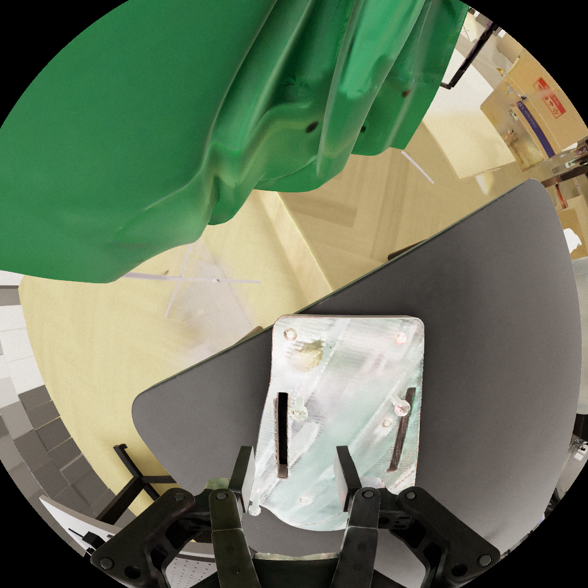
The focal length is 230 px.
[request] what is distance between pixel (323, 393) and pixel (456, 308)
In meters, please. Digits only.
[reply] 0.153
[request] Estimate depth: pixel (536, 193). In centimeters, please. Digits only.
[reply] 18.2
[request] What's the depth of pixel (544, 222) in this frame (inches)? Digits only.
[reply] 7.2
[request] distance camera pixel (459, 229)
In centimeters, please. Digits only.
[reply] 18.9
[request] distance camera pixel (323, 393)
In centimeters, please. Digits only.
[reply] 17.5
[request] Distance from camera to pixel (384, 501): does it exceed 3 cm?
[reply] yes
